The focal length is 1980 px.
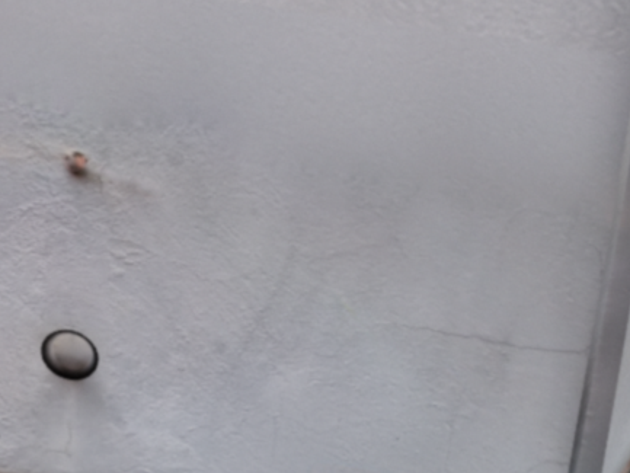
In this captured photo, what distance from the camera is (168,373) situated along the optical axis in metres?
2.394

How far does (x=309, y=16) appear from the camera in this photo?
6.998 ft

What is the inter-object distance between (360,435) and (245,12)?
55.4cm

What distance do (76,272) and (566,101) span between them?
62.5 centimetres

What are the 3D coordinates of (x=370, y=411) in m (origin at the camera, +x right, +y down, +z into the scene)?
(0.066, 0.209, 2.367)

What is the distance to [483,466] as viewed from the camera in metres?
2.375

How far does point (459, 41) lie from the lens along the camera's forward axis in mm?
2117

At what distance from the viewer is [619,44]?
2087 mm

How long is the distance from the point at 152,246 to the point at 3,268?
188mm

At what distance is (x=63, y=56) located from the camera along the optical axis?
2.216 m

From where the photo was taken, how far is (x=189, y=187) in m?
2.265

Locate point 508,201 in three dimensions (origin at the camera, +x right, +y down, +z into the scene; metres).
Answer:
(0.215, -0.039, 2.199)

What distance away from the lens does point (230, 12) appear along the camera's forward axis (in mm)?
2148

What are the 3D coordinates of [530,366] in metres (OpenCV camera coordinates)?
(0.251, 0.151, 2.295)

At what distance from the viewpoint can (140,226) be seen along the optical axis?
7.557 feet

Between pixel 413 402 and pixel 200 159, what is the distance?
0.390 meters
